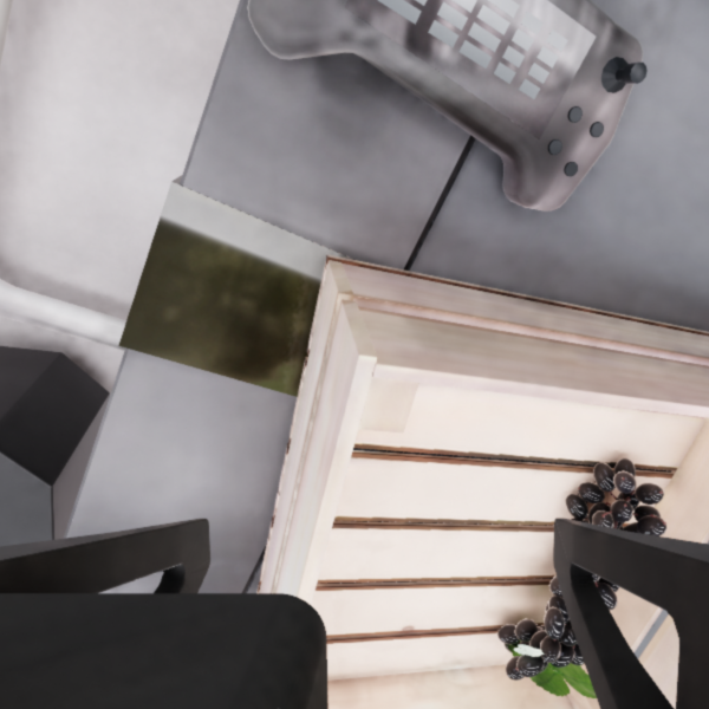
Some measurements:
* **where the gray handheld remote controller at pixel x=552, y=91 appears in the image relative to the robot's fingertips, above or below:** Above
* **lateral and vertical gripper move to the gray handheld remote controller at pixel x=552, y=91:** 8.4 centimetres right and 18.0 centimetres up
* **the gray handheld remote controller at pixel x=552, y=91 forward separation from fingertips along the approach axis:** 13.9 centimetres
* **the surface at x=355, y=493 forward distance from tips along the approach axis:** 23.2 centimetres
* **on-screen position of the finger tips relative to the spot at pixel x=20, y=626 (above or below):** Above
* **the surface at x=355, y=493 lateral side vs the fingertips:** Left
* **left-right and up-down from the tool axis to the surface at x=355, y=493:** 3.9 centimetres left and 8.8 centimetres down
